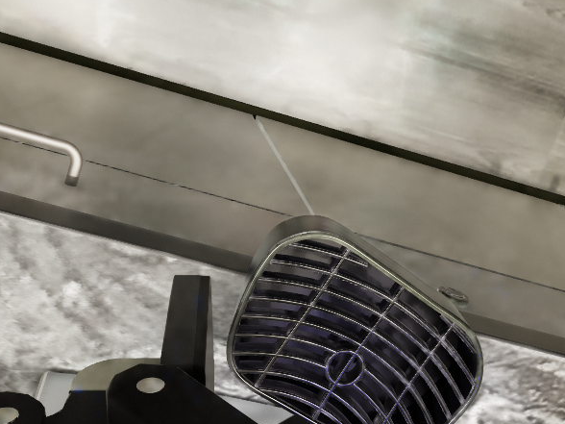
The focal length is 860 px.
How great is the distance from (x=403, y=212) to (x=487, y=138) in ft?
1.677

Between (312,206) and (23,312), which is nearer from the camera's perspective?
(23,312)

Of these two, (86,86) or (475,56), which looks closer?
(86,86)

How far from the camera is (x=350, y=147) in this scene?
122.3 centimetres

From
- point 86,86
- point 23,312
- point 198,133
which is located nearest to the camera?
point 23,312

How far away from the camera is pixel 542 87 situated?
131.0cm

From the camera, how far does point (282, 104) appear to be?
127.0 cm

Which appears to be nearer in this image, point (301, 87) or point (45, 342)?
point (45, 342)

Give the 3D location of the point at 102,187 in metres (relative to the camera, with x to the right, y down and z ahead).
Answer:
(-0.126, -0.017, 0.595)

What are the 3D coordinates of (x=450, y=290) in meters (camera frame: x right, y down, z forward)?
(0.115, 0.054, 0.594)

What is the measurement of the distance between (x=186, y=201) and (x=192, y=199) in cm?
1.1

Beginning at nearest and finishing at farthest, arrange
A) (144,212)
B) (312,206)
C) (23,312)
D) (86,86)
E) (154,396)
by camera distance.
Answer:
(154,396) < (23,312) < (144,212) < (312,206) < (86,86)

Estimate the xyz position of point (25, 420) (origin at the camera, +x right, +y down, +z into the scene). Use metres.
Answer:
(-0.032, 0.026, 0.105)

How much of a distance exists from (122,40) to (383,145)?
1.349ft

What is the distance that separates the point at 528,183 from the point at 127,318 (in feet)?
3.269

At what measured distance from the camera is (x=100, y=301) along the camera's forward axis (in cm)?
46.9

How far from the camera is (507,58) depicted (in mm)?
1292

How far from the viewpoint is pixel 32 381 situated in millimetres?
477

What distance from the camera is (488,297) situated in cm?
63.5

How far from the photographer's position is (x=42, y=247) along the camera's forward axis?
458 mm

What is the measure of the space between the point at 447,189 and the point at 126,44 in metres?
0.495

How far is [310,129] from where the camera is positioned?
4.163ft

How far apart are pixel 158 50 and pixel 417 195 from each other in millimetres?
462
